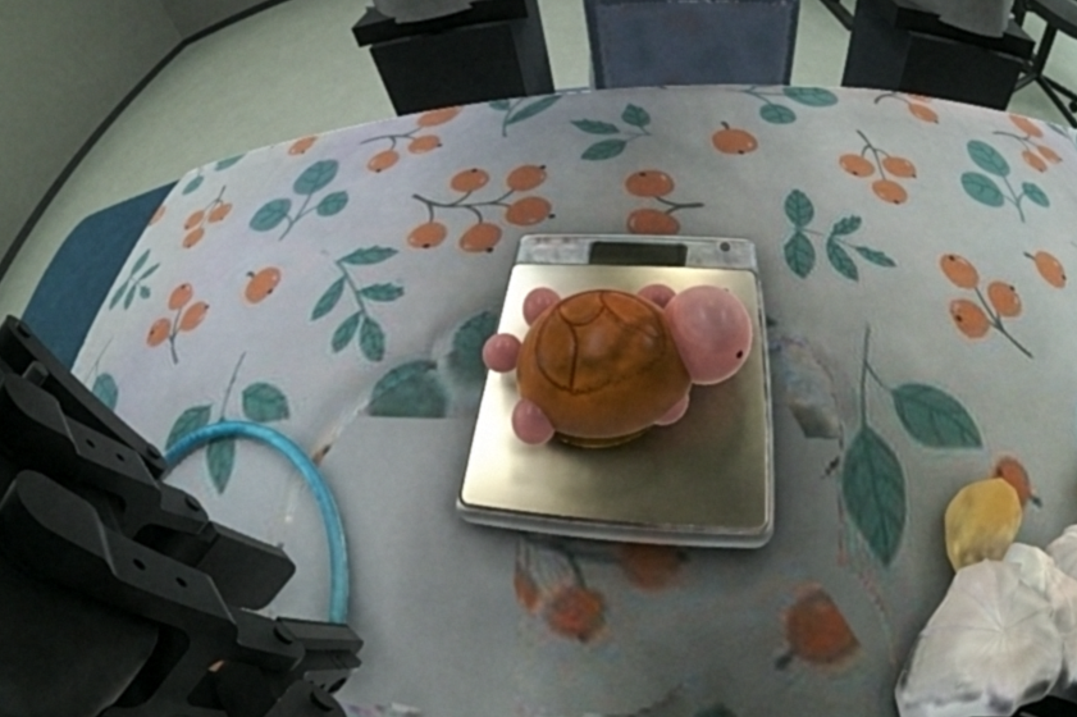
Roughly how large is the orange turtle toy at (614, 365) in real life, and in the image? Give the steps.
Physical size ≈ 7.9 cm
Opposite edges: (490, 368), (742, 362)
Size in pixels = √((742 − 490)² + (368 − 362)²) = 252 px
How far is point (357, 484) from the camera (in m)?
0.183
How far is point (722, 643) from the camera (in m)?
0.131
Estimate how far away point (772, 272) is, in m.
0.201
